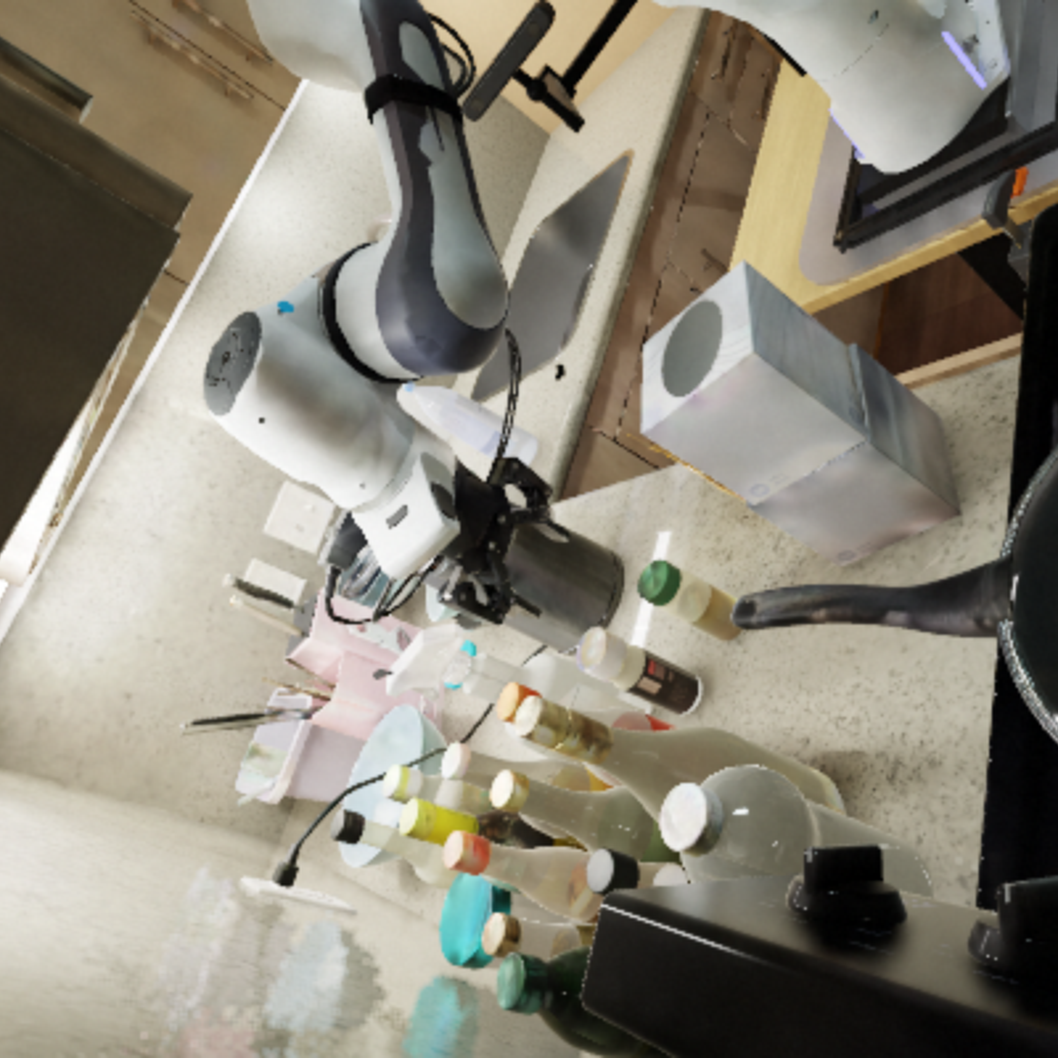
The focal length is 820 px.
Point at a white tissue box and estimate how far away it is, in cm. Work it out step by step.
Position in the image: (704, 395)
Edges: (679, 314), (813, 470)
Span in pixels = √((813 − 679)² + (470 − 314)²) = 206 px
True span ≈ 16.3 cm
Depth = focal length × true span ÷ span in pixels = 820 × 16.3 ÷ 206 = 64.9 cm
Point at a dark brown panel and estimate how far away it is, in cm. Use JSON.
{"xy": [54, 101], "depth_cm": 31.1}
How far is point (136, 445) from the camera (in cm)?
155.4
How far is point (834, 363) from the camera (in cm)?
64.2
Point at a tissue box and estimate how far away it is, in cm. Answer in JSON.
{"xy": [887, 466], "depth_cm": 63.7}
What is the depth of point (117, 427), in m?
1.537
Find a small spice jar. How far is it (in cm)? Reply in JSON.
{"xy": [649, 683], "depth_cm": 79.4}
